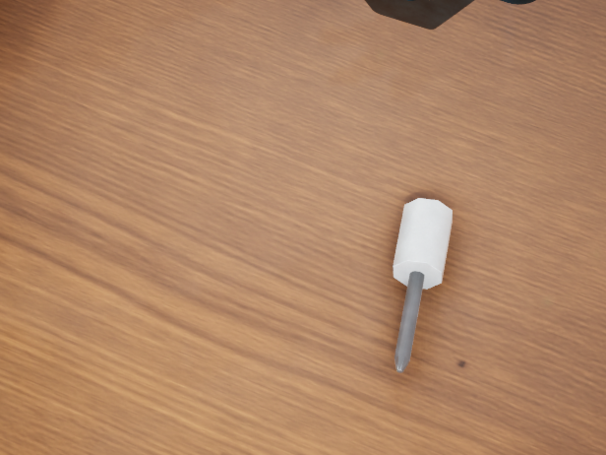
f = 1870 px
how far the pin at pixel (431, 243) from pixel (81, 52)
Give it in meters.
=> 0.140
depth of pixel (405, 122)
Give it in meters.
=> 0.573
Let me know the depth of the pin at pixel (431, 243). Give it in meters.
=> 0.531
